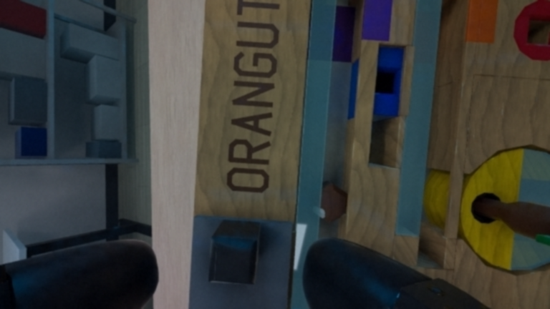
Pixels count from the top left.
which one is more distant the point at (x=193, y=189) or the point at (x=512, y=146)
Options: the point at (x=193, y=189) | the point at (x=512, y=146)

the point at (x=193, y=189)

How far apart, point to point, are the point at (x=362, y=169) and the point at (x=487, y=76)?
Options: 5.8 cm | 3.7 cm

5.8 cm

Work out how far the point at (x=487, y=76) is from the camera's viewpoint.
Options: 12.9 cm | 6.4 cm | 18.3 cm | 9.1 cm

9.1 cm

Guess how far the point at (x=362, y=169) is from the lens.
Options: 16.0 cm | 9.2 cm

9.2 cm

